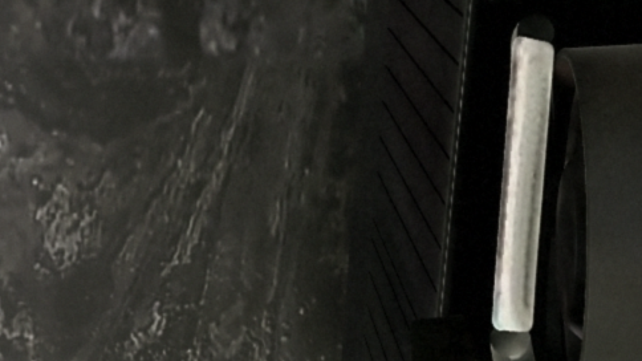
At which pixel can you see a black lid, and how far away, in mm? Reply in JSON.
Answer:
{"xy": [640, 349], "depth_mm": 210}

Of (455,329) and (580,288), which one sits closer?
(455,329)

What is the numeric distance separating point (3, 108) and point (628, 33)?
198 mm

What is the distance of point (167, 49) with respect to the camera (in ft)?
1.321

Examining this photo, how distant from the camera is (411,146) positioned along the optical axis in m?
0.299

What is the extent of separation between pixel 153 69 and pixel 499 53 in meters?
0.114

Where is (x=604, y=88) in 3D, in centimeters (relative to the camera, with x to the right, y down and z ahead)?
(5.1, -1.7, 22.1)

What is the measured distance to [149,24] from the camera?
1.311ft

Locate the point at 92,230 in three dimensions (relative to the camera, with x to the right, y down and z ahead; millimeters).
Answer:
(-74, 16, 418)

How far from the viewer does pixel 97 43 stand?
0.399 metres

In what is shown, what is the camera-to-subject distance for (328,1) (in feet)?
1.328

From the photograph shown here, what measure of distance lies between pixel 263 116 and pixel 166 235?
51mm

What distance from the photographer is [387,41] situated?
0.333 metres

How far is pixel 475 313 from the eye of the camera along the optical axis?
11.64 inches

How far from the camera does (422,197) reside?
0.286 metres

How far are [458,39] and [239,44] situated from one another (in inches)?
6.37
